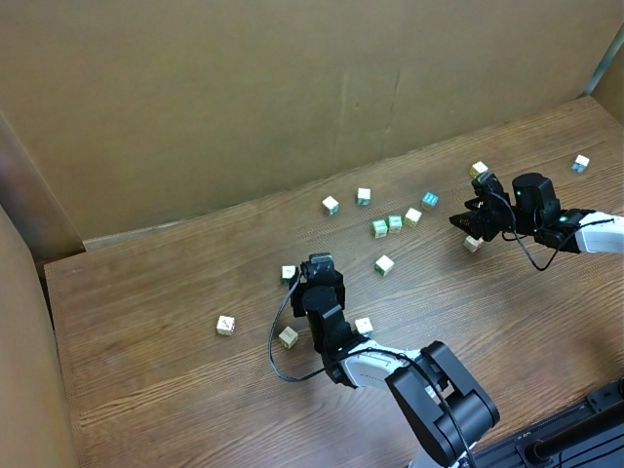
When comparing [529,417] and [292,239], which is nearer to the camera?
[529,417]

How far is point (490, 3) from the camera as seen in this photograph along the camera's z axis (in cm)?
112.8

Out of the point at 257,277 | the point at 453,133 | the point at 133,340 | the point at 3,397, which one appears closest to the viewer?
the point at 3,397

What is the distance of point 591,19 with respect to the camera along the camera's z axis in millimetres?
1318

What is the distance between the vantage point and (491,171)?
1.418 meters

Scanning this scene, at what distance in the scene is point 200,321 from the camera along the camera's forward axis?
1145 millimetres

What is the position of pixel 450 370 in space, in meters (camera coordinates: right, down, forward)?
(0.176, 0.172, 0.659)

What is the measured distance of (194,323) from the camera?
114.2cm

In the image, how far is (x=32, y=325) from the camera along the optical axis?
1.005 m

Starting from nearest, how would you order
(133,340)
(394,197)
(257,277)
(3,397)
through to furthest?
(3,397), (133,340), (257,277), (394,197)

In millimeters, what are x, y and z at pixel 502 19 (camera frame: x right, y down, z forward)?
(432, -487, 1182)

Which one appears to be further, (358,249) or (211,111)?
(358,249)

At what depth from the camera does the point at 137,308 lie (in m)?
1.156

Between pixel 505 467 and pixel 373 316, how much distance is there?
1.273 feet

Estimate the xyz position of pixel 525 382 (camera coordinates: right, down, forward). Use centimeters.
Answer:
(44.8, 31.2, 109.5)

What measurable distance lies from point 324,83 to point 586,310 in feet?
2.579

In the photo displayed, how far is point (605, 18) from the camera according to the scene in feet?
4.383

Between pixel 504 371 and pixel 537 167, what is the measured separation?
2.015ft

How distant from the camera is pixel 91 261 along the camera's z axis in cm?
121.7

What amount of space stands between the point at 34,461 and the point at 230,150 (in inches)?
27.88

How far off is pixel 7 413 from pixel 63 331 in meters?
0.393

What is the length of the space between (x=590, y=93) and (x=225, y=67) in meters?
1.217
